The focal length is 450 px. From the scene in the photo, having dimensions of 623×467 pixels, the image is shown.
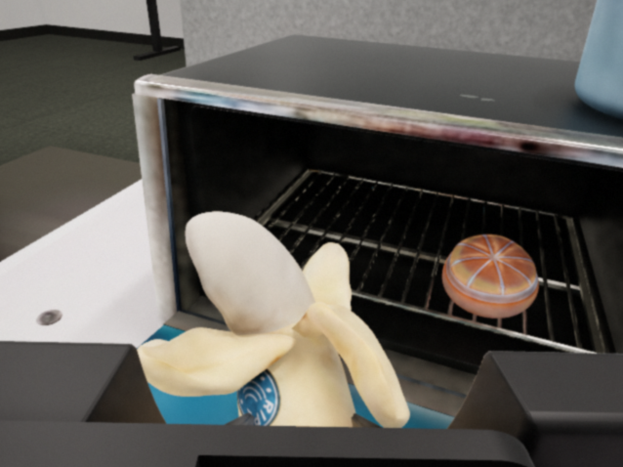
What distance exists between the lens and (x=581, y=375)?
0.047 m

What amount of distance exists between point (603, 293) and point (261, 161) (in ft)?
0.909

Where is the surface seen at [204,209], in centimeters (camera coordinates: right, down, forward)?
(-7.5, -1.7, 31.5)

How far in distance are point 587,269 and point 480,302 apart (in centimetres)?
12.8

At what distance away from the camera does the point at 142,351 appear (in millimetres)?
129

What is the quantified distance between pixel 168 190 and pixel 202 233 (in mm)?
143

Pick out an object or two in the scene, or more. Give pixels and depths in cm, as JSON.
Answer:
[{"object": "peeled banana", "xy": [285, 331], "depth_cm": 15.9}, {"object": "halved orange", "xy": [496, 285], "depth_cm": 26.5}]

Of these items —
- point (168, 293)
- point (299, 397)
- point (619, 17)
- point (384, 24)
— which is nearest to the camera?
point (299, 397)

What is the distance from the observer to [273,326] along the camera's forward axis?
160mm

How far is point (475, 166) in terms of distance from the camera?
43.4 cm

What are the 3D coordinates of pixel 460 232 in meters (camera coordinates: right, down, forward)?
(0.145, -0.001, 0.436)

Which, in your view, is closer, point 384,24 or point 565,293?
point 565,293

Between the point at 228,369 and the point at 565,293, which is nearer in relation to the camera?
the point at 228,369

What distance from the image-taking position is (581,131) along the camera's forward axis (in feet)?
0.680

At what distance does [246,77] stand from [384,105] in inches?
3.63

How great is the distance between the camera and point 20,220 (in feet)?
5.346

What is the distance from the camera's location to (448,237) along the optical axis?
0.426m

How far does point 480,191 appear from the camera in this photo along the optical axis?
0.443m
